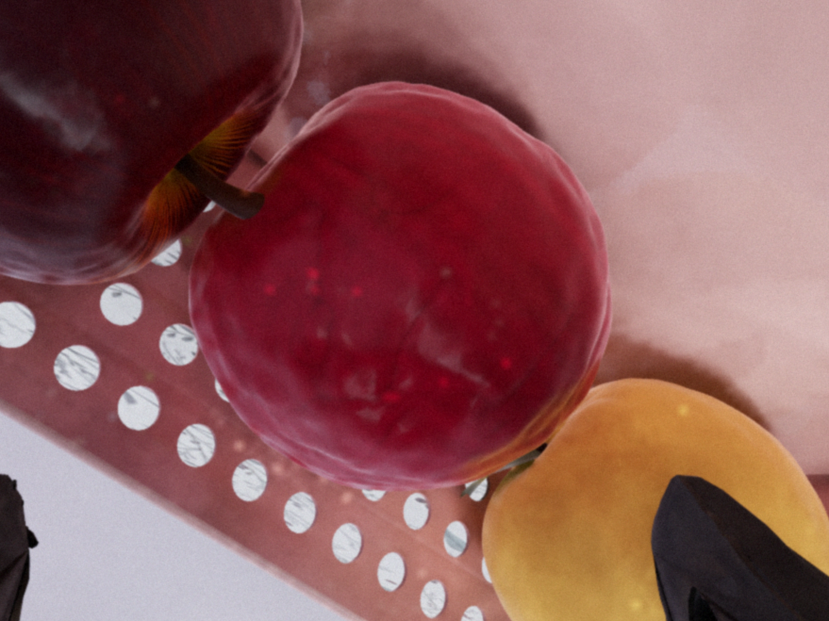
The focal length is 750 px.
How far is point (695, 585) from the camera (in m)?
0.095
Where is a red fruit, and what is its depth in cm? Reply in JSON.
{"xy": [427, 237], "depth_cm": 10.0}
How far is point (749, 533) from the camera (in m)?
0.088
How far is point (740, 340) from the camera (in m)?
0.165
